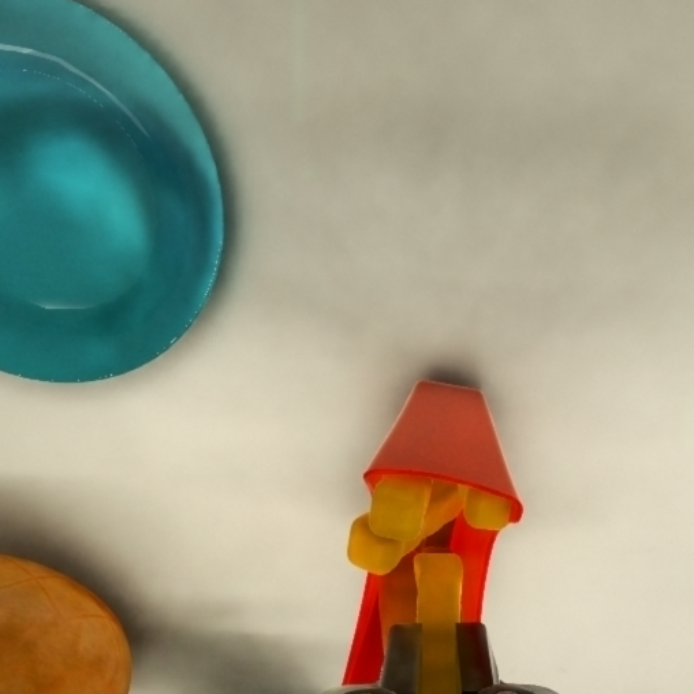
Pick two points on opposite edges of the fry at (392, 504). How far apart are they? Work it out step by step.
Physical size ~ 1.2 cm
Opposite edges: (371, 500), (426, 511)
Apparent size = sqrt((426 - 371)**2 + (511 - 500)**2) = 56 px
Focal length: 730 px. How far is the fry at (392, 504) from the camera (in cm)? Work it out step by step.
Depth = focal length * physical size / apparent size = 730 * 1.2 / 56 = 15.6 cm
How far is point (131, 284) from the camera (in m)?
0.211
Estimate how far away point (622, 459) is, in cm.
23.2
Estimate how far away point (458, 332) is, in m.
0.217
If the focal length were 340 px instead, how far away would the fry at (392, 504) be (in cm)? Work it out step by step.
Depth = focal length * physical size / apparent size = 340 * 1.2 / 56 = 7.3 cm
